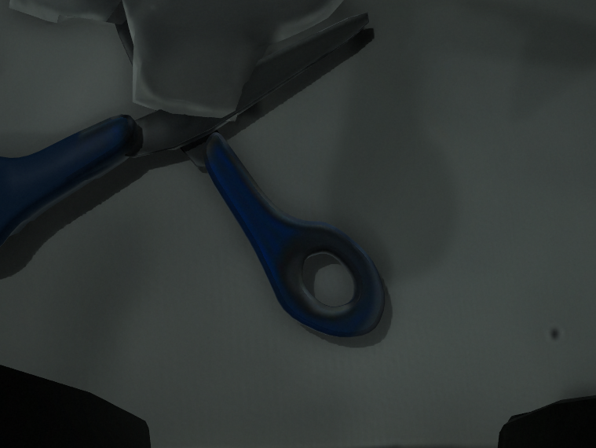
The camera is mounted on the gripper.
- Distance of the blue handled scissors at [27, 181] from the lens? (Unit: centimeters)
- about 18.7 centimeters
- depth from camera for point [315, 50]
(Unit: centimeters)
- about 20.7 centimeters
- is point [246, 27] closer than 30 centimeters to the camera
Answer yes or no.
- yes
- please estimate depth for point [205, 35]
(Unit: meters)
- about 0.196 meters
